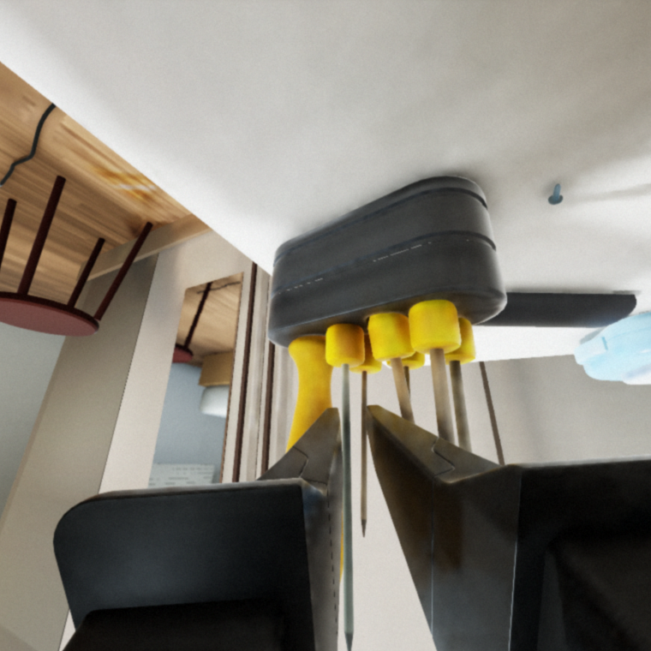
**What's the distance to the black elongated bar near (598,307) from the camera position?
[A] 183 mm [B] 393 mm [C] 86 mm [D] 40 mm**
A

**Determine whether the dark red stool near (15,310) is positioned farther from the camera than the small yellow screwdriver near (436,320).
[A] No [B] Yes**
B

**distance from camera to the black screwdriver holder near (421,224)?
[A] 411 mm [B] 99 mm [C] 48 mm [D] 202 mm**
B

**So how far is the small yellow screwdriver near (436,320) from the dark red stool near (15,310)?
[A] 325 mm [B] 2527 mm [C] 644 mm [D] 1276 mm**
D

